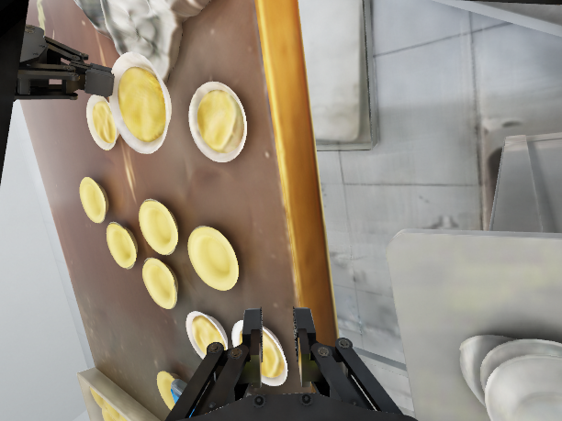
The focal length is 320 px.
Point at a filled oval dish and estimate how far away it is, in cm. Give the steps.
Pixel: (148, 128)
Edges: (127, 52), (152, 152)
Apparent size = sqrt((152 - 127)^2 + (152 - 52)^2) = 103 px
Actual size ≈ 7.4 cm
Distance from the camera = focal length * actual size / apparent size = 320 * 7.4 / 103 = 23.0 cm
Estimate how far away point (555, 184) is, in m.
0.395
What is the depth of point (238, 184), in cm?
32.3
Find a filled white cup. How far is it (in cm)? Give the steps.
Pixel: (219, 124)
Edges: (218, 81), (218, 162)
Apparent size = 162 - 81 = 81 px
Actual size ≈ 7.5 cm
Distance from the camera = focal length * actual size / apparent size = 320 * 7.5 / 81 = 29.6 cm
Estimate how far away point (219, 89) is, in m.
0.295
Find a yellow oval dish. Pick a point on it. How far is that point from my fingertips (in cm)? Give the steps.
Where the fingertips would meet: at (277, 314), depth ≈ 16.9 cm
Yellow oval dish: at (219, 263), depth ≈ 36.8 cm
Ahead = object depth - fingertip depth = 36.8 - 16.9 = 19.9 cm
Right of the fingertips ≈ -5.7 cm
Down from the fingertips ≈ 3.1 cm
Straight-line distance = sqrt(ahead^2 + right^2 + down^2) = sqrt(19.9^2 + (-5.7)^2 + 3.1^2) = 20.9 cm
